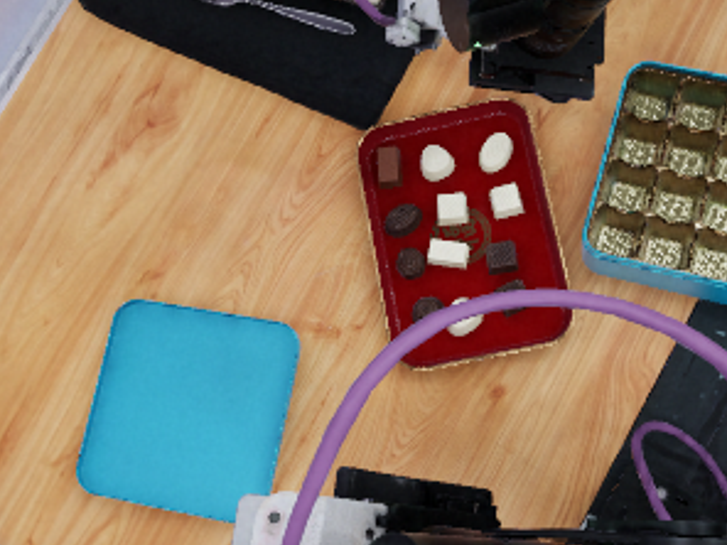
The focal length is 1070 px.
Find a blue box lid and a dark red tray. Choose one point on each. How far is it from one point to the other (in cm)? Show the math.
Blue box lid: at (178, 418), depth ≈ 99.1 cm
Dark red tray: at (526, 227), depth ≈ 97.4 cm
Gap across the image ≈ 36.7 cm
Depth gap = 99.1 − 97.4 = 1.7 cm
Total distance = √(gap across the image² + depth gap²) = √(36.7² + 1.7²) = 36.7 cm
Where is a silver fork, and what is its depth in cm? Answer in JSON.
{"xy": [345, 28], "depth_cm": 105.1}
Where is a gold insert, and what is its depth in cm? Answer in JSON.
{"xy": [706, 202], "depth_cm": 91.5}
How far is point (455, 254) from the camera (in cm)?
96.5
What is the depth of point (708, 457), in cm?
87.1
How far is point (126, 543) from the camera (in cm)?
97.5
